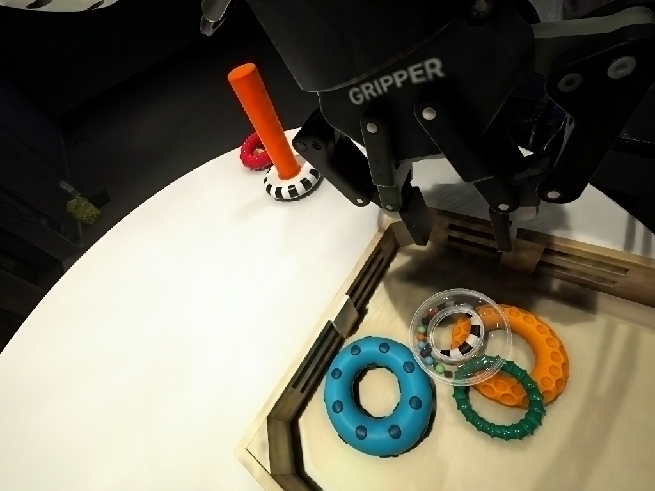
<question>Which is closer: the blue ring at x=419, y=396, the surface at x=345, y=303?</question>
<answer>The blue ring at x=419, y=396.</answer>
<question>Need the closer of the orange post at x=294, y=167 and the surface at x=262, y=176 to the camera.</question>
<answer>The orange post at x=294, y=167.</answer>
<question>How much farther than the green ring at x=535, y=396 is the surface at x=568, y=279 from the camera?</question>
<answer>6.8 cm.</answer>
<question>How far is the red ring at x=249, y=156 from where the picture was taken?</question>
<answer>56.1 cm.</answer>
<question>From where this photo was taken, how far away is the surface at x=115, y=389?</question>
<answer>35.7 cm.</answer>
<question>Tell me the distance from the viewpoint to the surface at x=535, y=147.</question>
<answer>48.3 cm.</answer>
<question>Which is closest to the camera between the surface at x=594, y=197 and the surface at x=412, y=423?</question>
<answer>The surface at x=412, y=423.</answer>
